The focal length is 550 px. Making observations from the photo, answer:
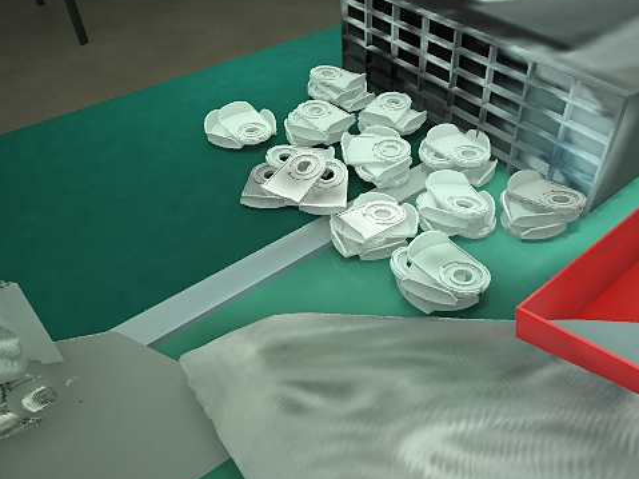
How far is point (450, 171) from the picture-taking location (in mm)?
655

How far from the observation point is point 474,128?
728mm

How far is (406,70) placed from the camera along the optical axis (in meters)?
0.787

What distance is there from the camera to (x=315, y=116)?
0.771m

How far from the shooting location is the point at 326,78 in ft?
2.772

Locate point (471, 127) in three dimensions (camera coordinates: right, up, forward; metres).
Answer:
(0.208, 0.153, 0.731)

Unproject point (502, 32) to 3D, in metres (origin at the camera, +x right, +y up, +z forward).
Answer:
(0.224, 0.253, 0.648)

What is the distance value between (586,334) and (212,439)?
1.068 ft

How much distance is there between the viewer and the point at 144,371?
51.7 cm

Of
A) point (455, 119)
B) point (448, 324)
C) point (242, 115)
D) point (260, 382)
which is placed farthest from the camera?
point (242, 115)

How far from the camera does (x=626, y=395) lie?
1.328 ft

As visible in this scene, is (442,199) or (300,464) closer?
(300,464)

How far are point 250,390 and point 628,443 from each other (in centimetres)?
28.0

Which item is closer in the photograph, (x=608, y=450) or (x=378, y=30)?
(x=608, y=450)

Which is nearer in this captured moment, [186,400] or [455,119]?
[186,400]

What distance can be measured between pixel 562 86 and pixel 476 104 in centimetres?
12.2

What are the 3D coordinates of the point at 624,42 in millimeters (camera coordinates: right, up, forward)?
(361, 234, 616)

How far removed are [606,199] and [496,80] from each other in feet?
0.652

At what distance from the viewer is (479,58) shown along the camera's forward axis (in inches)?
25.78

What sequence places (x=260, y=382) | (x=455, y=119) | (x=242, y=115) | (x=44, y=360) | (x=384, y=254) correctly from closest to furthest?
(x=260, y=382)
(x=44, y=360)
(x=384, y=254)
(x=455, y=119)
(x=242, y=115)

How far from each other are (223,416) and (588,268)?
34.5 cm

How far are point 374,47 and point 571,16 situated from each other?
0.920ft

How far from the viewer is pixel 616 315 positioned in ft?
1.736
